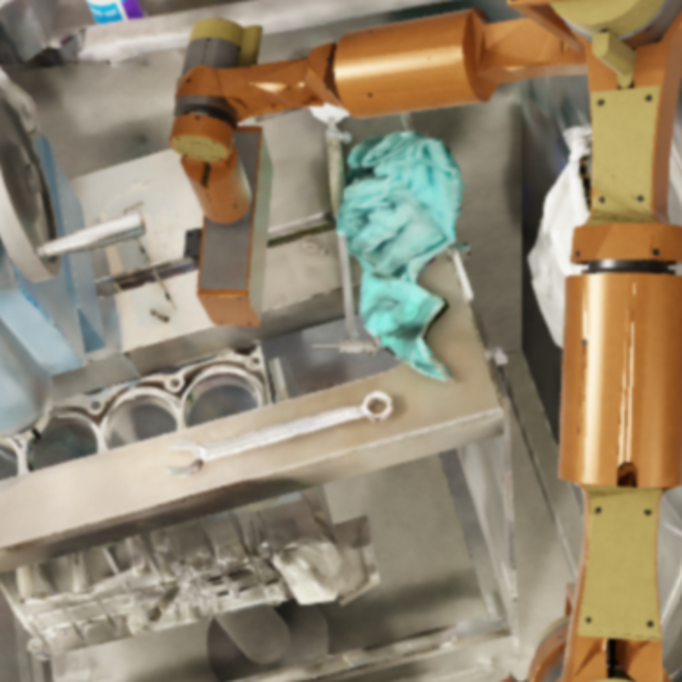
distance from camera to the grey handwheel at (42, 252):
0.9 meters
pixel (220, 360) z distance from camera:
1.3 meters
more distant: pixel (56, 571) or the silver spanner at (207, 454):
pixel (56, 571)
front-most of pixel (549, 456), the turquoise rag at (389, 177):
the turquoise rag at (389, 177)
